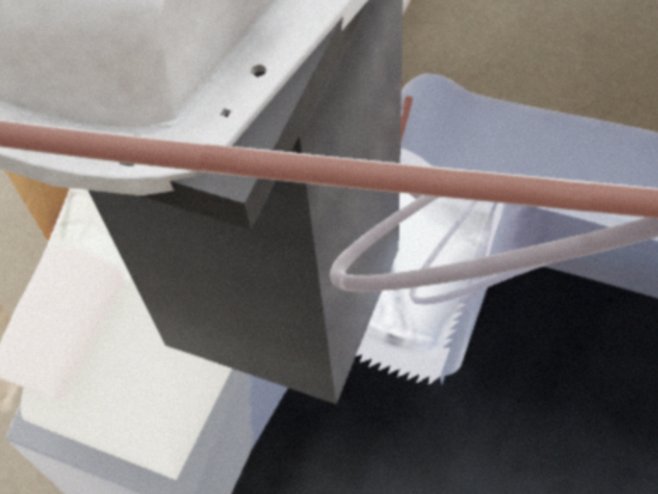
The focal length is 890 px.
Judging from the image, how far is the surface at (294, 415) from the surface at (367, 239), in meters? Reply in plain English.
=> The surface at (294, 415) and the surface at (367, 239) sit about 0.474 m from each other.
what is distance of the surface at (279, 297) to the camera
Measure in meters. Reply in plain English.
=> The distance from the camera to the surface at (279, 297) is 0.531 m.
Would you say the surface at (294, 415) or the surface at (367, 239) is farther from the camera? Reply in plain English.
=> Seen from the camera, of the surface at (294, 415) and the surface at (367, 239) the further one is the surface at (294, 415).
